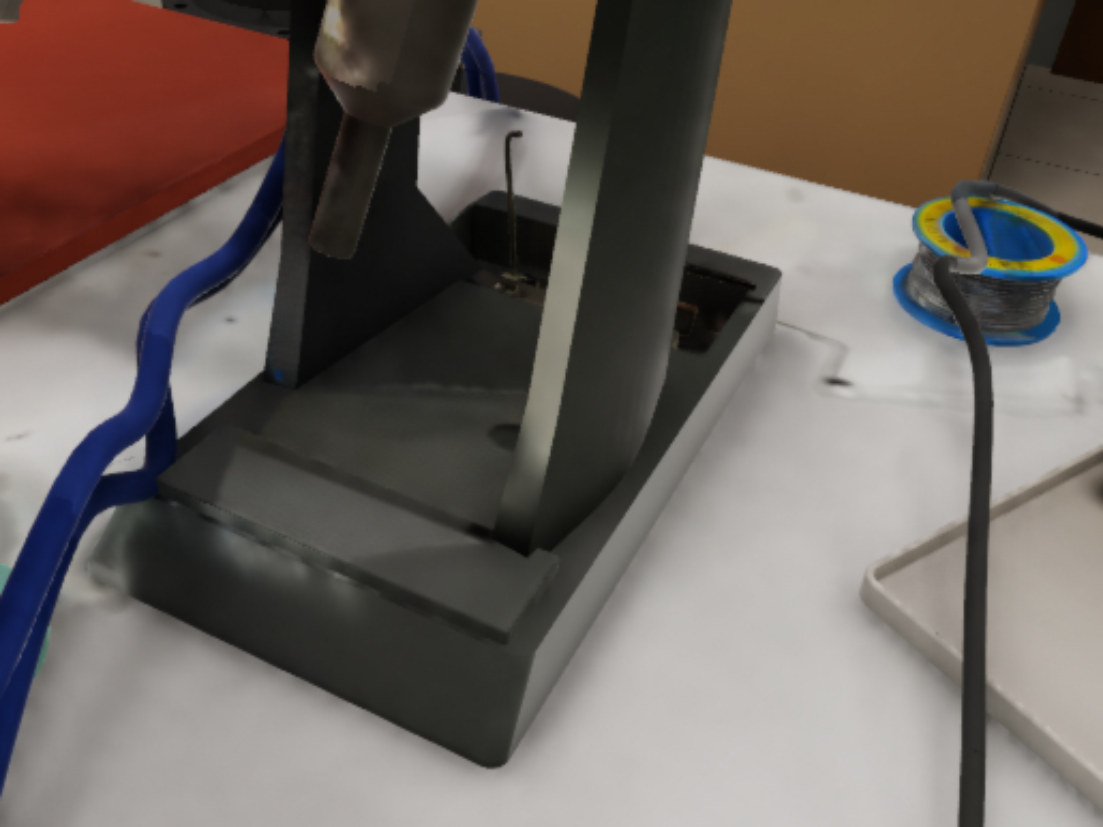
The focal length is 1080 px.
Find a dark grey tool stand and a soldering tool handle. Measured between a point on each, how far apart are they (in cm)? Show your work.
Dark grey tool stand: at (343, 472), depth: about 17.8 cm
Soldering tool handle: at (378, 93), depth: about 15.6 cm
Gap in the image plane: about 5.6 cm
Depth gap = 17.8 - 15.6 = 2.2 cm
Distance = sqrt(gap in the image plane^2 + depth gap^2) = sqrt(5.6^2 + 2.2^2) = 6.0 cm
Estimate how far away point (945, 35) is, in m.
1.778
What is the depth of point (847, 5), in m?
1.824
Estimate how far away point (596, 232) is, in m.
0.149
